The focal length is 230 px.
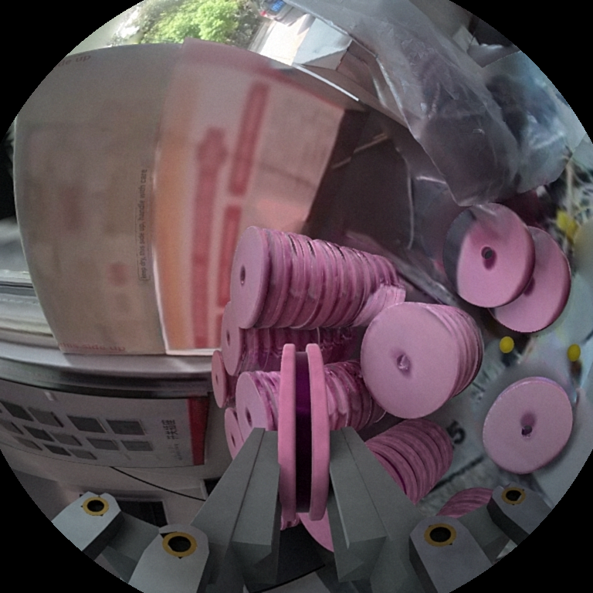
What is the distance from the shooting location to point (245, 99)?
0.744 feet

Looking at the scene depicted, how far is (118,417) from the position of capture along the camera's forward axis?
0.37 metres

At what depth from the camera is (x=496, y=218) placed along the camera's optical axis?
0.13 metres

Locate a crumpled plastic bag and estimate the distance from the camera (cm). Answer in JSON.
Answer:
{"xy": [462, 113], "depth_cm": 9.5}

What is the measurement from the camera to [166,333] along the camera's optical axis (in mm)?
413

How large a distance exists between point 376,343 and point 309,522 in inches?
6.73

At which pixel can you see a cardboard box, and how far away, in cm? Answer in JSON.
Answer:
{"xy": [103, 263], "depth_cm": 28.4}

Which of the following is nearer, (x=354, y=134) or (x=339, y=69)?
(x=339, y=69)

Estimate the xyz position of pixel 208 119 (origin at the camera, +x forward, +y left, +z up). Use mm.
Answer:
(228, 119, 238)

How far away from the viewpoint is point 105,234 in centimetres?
26.1

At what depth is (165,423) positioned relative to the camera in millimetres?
446

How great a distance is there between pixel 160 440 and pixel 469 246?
788mm

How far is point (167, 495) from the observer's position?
3.237ft

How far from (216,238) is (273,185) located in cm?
12.1

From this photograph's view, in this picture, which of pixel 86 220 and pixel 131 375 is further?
pixel 131 375

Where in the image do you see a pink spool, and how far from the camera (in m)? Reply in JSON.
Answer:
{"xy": [305, 407], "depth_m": 0.069}

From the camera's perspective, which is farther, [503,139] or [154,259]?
[154,259]

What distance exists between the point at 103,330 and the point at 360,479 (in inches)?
20.03

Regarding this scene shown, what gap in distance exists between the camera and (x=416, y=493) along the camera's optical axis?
0.12 meters

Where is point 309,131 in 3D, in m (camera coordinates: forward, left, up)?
(0.282, -0.019, 0.247)
